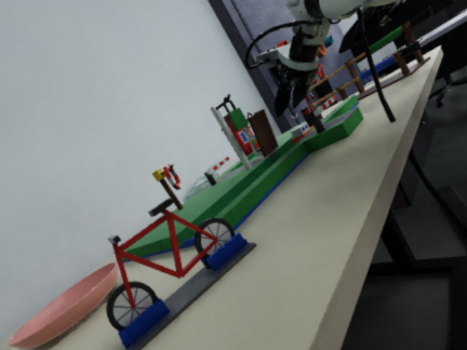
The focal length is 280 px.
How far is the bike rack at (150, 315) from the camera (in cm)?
25.2
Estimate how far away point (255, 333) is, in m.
0.168
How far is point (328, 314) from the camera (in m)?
0.155
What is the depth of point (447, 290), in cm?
104.5
